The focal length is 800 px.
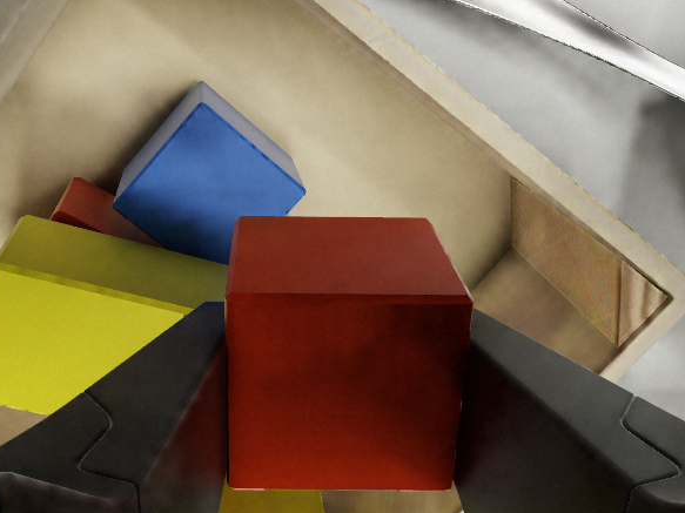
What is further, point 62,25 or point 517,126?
point 517,126

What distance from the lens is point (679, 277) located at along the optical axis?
6.08 inches

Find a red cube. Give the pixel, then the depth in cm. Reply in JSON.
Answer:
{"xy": [376, 304], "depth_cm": 9.1}

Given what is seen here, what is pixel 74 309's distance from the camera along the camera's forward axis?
5.38 inches

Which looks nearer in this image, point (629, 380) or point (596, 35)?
point (596, 35)

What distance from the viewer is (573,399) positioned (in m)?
0.079

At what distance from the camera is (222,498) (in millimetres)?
175

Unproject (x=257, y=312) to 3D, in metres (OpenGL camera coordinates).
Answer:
(-0.010, -0.006, -0.090)

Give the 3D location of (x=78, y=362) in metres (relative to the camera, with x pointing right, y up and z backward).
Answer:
(-0.048, -0.019, -0.140)

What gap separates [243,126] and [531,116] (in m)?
0.075

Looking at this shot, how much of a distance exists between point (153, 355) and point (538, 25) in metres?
0.122

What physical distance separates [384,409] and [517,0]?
4.28 inches

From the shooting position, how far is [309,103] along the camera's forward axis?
18.8cm

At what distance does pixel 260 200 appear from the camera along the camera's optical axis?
0.165m

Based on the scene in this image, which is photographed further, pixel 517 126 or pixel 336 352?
pixel 517 126

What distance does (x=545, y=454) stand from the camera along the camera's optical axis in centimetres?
7.7

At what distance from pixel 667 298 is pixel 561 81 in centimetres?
6.8

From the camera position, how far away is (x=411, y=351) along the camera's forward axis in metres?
0.093
